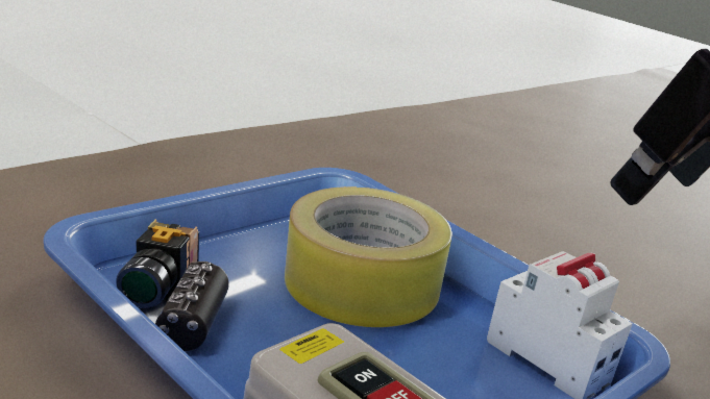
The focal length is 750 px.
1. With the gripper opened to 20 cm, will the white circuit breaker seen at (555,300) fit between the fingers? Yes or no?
yes
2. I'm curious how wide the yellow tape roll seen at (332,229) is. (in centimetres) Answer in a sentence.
Measured across, the yellow tape roll seen at (332,229) comes to 10.6 cm.
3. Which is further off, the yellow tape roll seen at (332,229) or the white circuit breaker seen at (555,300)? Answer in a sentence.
Comparing the yellow tape roll seen at (332,229) with the white circuit breaker seen at (555,300), the object at greater depth is the yellow tape roll.
